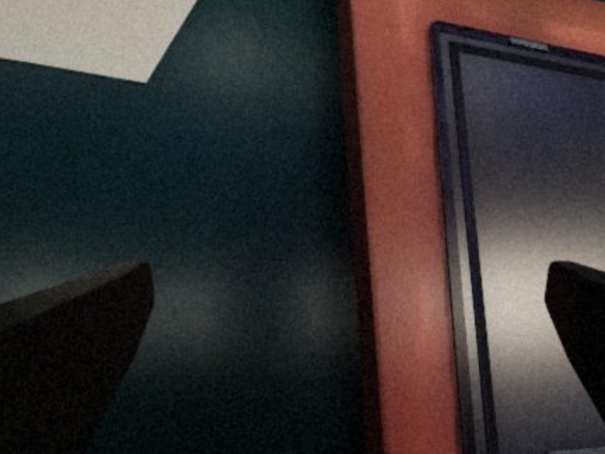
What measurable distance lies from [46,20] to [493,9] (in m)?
0.23

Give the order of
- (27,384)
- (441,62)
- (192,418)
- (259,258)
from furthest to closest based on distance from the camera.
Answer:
(441,62)
(259,258)
(192,418)
(27,384)

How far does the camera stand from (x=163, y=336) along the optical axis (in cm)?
21.1

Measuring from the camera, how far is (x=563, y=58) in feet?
0.92

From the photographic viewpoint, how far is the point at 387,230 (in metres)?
0.23

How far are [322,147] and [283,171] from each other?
0.02m

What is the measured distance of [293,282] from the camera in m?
0.23

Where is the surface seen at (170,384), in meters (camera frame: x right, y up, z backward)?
(-0.051, -0.061, -0.207)

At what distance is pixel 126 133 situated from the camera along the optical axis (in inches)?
8.99

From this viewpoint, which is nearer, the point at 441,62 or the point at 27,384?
the point at 27,384

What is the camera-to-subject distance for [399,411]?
20.7cm

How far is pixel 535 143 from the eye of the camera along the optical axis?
259 mm

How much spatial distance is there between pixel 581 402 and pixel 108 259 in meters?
0.21

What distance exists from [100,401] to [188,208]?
13.7cm

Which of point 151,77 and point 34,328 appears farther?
point 151,77

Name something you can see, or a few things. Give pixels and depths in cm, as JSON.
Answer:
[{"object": "orange tray", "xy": [388, 199], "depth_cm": 23.0}]

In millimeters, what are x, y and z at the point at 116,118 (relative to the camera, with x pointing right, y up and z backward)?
(-80, 47, -229)

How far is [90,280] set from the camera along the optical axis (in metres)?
0.10
